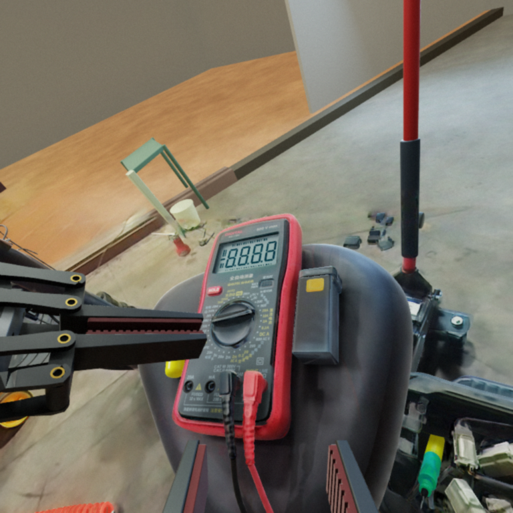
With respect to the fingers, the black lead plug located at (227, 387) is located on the left.
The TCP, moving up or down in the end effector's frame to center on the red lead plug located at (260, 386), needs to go 1.3 cm down.
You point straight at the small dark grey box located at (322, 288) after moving 4.5 cm right and 3.5 cm up.
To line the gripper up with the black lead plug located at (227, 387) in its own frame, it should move 2.3 cm left and 1.7 cm down.
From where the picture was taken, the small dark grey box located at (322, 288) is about 23.4 cm away.
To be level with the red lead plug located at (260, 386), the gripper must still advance 7.0 cm.
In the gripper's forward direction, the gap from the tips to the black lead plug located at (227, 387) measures 7.4 cm.
